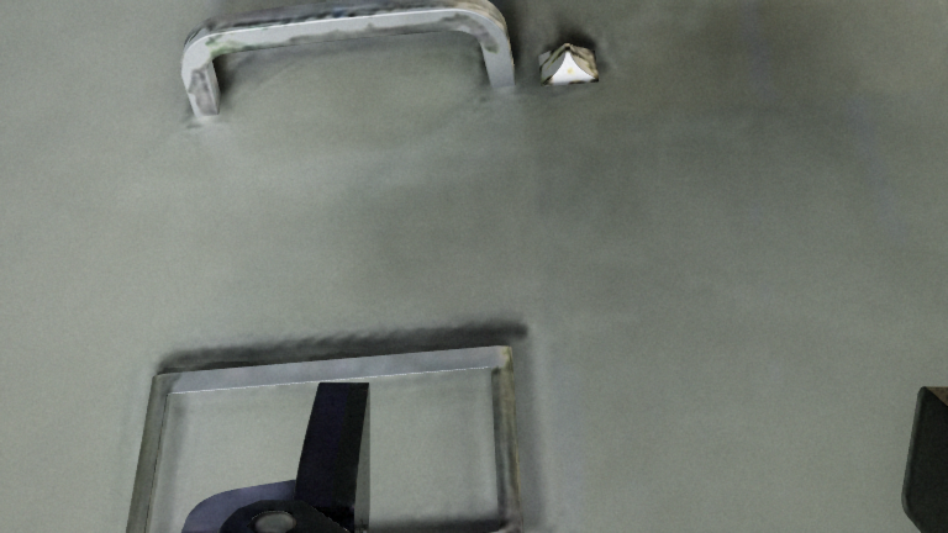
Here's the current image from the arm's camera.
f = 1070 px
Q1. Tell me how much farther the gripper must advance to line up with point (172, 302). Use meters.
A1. About 0.100 m.

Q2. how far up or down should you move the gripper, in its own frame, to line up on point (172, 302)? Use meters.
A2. Down: 0.016 m.

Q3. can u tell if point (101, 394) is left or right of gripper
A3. Left.

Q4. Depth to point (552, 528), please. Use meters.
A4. About 0.224 m.

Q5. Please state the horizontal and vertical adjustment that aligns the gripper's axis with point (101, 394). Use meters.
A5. Left: 0.111 m; down: 0.031 m.

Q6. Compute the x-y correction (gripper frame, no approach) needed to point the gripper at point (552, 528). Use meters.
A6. Left: 0.007 m; down: 0.045 m.

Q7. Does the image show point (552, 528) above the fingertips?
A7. No.

